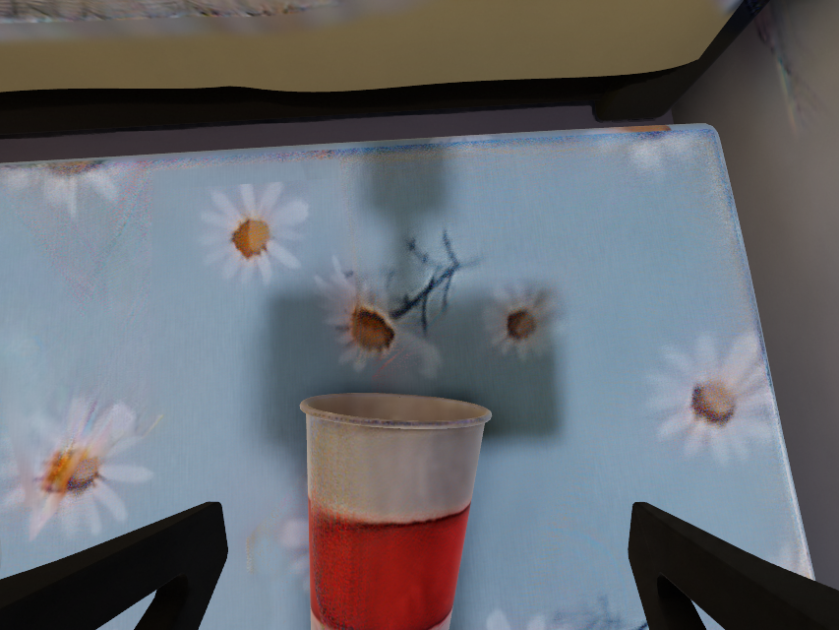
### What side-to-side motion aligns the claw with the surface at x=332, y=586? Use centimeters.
3.8 cm to the left

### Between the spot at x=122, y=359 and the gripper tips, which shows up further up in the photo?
the spot at x=122, y=359

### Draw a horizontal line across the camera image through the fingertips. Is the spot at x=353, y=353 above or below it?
above

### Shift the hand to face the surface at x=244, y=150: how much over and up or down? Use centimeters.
11.2 cm to the left / 9.6 cm up

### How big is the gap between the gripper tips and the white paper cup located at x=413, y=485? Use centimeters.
roughly 5.9 cm

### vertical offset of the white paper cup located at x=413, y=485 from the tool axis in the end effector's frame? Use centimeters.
2.6 cm down

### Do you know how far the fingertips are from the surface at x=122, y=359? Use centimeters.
roughly 20.5 cm

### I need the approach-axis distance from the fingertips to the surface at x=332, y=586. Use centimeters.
roughly 4.7 cm

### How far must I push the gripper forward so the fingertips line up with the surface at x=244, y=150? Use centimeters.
roughly 18.2 cm

